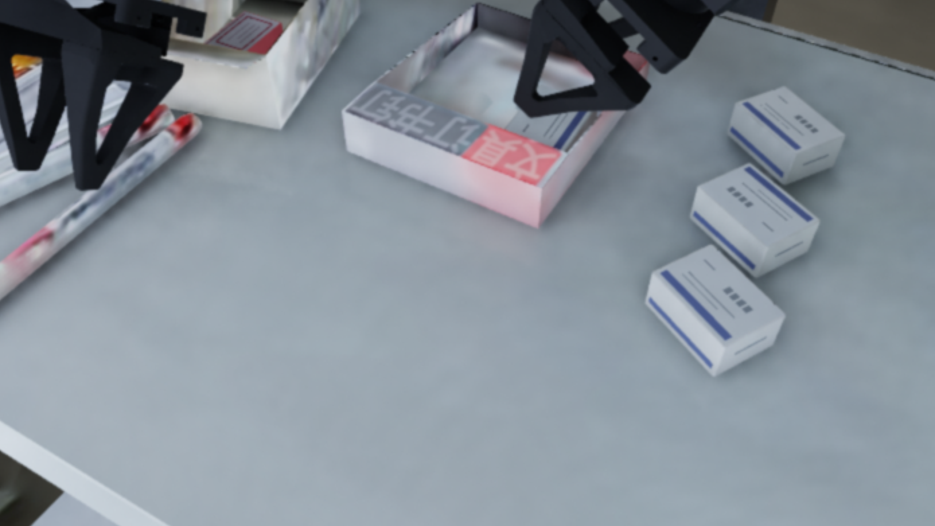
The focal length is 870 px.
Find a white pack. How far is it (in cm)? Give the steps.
Pixel: (797, 139)
Opposite edges: (741, 101), (826, 169)
Apparent span = sqrt((826 - 741)**2 + (169 - 101)**2) = 109 px
Physical span ~ 6.4 cm
Distance = focal length * physical span / apparent span = 870 * 6.4 / 109 = 51.1 cm
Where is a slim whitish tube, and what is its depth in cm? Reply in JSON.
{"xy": [23, 268], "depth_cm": 43.9}
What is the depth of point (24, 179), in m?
0.480
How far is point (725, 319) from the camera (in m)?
0.407
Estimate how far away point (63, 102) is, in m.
0.466
